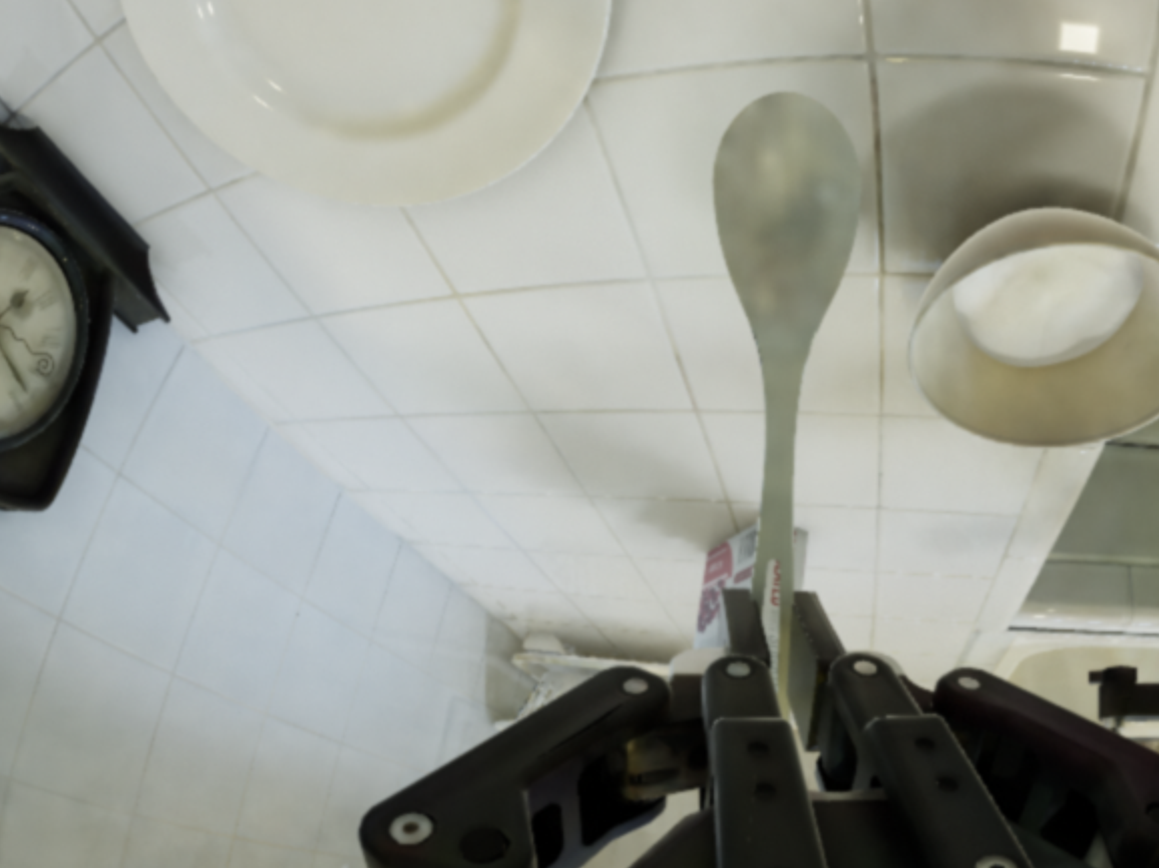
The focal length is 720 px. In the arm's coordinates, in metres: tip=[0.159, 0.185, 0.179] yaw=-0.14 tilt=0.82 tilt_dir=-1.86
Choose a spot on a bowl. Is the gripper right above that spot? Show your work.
Bowl: pixel (1019, 401)
Going straight down, the gripper lands at: (811, 151)
Gap right in the picture ≈ 0.118 m
Gap up in the picture ≈ -0.079 m
Picture right, in the arm's axes = (cos(yaw), sin(yaw)) = (cos(-0.14), sin(-0.14)) = (0.990, -0.140)
Picture up, in the arm's axes = (-sin(yaw), cos(yaw)) = (0.140, 0.990)
Move = gap right × picture right + gap up × picture up = 0.118 × (0.990, -0.140) + (-0.079) × (0.140, 0.990) = (0.106, -0.095) m
Goal = tip + move = (0.159, 0.185) + (0.106, -0.095) = (0.265, 0.090) m
Distance to move = √(0.106² + (-0.095)²) = 0.142 m
Lined up (within 0.02 m)? 0.142 ≥ 0.02, so no
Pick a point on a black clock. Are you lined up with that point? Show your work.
Black clock: pixel (33, 299)
Going straight down, the gripper lands at: (811, 151)
Gap right in the picture ≈ -0.404 m
Gap up in the picture ≈ -0.042 m
Picture right, in the arm's axes = (cos(yaw), sin(yaw)) = (cos(-0.14), sin(-0.14)) = (0.990, -0.140)
Picture up, in the arm's axes = (-sin(yaw), cos(yaw)) = (0.140, 0.990)
Move = gap right × picture right + gap up × picture up = -0.404 × (0.990, -0.140) + (-0.042) × (0.140, 0.990) = (-0.406, 0.015) m
Goal = tip + move = (0.159, 0.185) + (-0.406, 0.015) = (-0.247, 0.200) m
Distance to move = √((-0.406)² + 0.015²) = 0.406 m
Lined up (within 0.02 m)? 0.406 ≥ 0.02, so no
